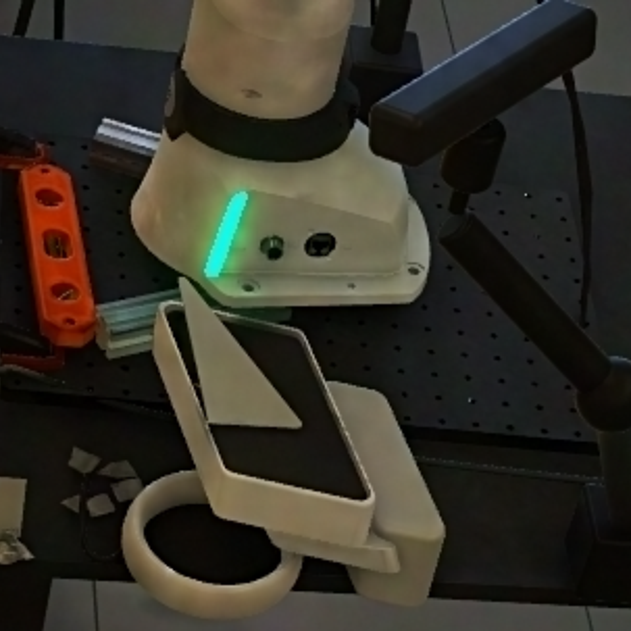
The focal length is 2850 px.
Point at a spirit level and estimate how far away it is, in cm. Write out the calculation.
Position in the image: (55, 278)
Endpoints: (29, 260), (83, 251)
Span in the image = √((83 − 29)² + (260 − 251)²) = 55 px
Actual span ≈ 4.0 cm
Distance = focal length × actual span ÷ span in the image = 2850 × 4.0 ÷ 55 = 207.3 cm
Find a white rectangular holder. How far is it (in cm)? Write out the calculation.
Position in the image: (296, 475)
Endpoints: (158, 367), (445, 527)
Span in the image = √((445 − 158)² + (527 − 367)²) = 329 px
Actual span ≈ 22.7 cm
Distance = focal length × actual span ÷ span in the image = 2850 × 22.7 ÷ 329 = 196.6 cm
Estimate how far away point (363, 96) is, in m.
2.301
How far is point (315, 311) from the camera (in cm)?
211.5
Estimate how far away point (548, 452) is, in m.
2.070
